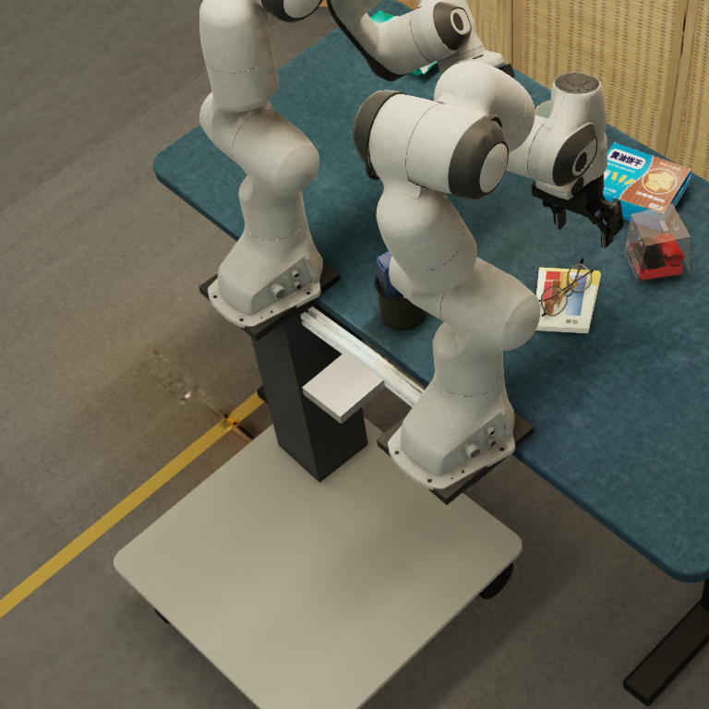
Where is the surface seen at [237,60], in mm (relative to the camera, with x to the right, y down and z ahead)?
(-182, -457, 2239)

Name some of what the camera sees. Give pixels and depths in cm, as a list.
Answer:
- black round pen holder (402,312): 255.2 cm
- eyeglasses (554,300): 255.6 cm

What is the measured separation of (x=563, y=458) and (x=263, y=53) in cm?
81.9

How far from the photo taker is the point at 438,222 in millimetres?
1923

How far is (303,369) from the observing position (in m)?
2.80

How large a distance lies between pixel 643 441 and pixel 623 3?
1468 millimetres

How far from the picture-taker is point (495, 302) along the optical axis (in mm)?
2098

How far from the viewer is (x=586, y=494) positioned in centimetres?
233.6

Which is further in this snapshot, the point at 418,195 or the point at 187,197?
the point at 187,197

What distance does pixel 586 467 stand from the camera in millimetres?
2368

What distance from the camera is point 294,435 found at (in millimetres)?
3018

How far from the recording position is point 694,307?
2.55m

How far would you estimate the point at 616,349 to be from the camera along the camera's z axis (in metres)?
2.52

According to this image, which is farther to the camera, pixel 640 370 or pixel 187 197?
pixel 187 197

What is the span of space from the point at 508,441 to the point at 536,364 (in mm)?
187

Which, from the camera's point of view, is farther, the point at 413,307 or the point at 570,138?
the point at 413,307

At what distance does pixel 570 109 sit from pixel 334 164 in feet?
2.51

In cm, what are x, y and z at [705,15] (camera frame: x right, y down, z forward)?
(80.8, -78.0, 331.1)
